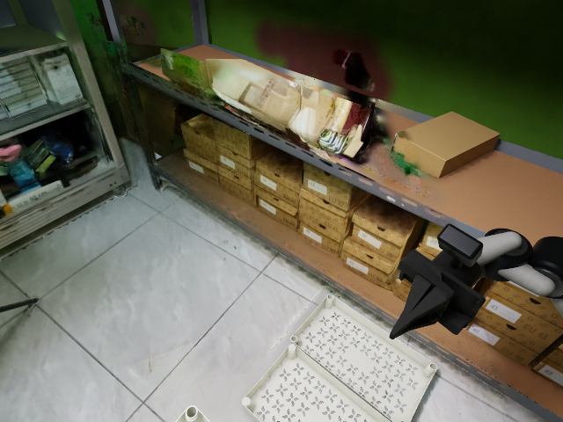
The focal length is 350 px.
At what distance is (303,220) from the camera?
3.622 ft

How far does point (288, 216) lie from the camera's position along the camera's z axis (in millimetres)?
1170

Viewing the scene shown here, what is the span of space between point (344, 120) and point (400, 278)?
1.336ft

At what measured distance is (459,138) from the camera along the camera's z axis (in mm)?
805

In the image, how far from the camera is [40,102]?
3.921 ft

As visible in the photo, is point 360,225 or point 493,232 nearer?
point 493,232

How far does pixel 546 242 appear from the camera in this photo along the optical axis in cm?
45.9

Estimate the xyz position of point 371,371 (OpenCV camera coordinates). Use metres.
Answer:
(0.243, 0.433, 0.948)

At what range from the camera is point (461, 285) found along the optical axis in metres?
0.420

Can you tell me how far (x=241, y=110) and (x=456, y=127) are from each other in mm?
531

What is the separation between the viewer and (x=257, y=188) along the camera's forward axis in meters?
1.194

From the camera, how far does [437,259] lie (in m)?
0.461

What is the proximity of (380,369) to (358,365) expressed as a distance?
59 millimetres

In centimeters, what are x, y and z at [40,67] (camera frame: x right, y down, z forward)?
(-78.4, -46.9, 114.5)

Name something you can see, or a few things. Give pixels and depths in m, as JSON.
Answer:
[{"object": "cream plastic tray", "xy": [423, 379], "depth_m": 0.936}, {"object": "carton", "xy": [440, 157], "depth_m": 0.751}]

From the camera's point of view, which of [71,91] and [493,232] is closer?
[493,232]

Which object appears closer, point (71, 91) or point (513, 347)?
point (513, 347)

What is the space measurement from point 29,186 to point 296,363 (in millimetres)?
1050
